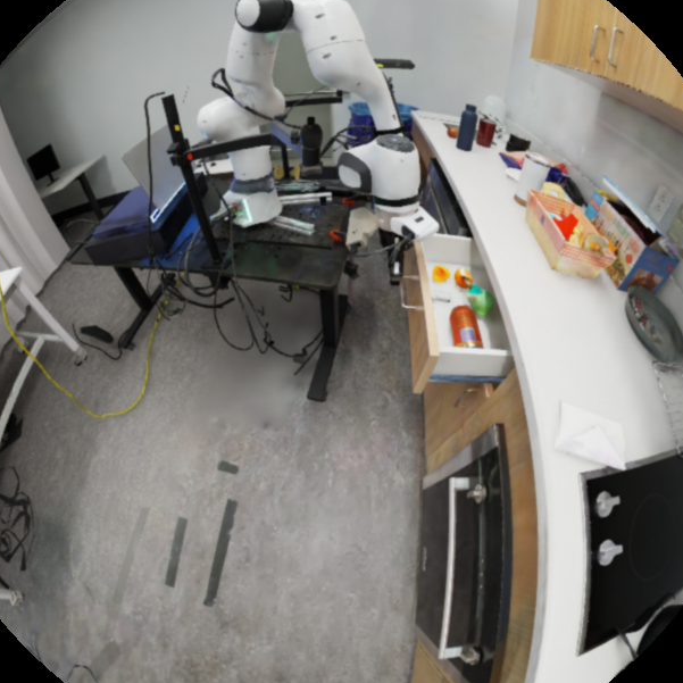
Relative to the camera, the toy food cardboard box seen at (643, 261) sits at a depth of 46.9 centimeters.
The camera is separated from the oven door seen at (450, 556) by 49.9 centimeters.
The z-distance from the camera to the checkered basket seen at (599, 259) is 50.5 centimeters.
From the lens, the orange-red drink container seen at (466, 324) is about 61.0 centimeters away.
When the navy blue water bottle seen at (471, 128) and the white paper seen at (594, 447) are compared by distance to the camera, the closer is the white paper.
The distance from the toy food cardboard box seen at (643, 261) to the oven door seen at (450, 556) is 85.2 centimeters.
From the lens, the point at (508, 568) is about 35.8 centimeters away.
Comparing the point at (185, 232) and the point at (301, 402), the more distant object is the point at (301, 402).
